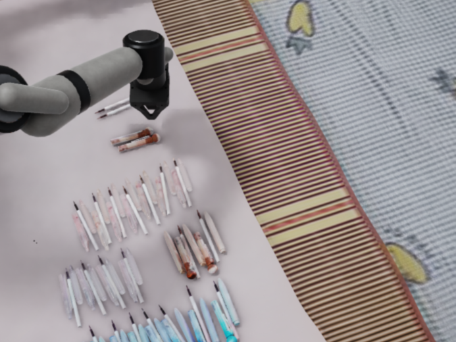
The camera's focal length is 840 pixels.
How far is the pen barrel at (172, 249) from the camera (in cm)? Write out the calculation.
True size ≈ 8.4 cm
Opposite edges: (164, 230), (183, 273)
Size in pixels = √((183 - 164)² + (273 - 230)²) = 47 px
Depth = focal length × true size / size in pixels = 840 × 8.4 / 47 = 150.1 cm
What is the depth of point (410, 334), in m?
1.346
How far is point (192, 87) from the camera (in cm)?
162.5
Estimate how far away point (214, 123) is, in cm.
158.0
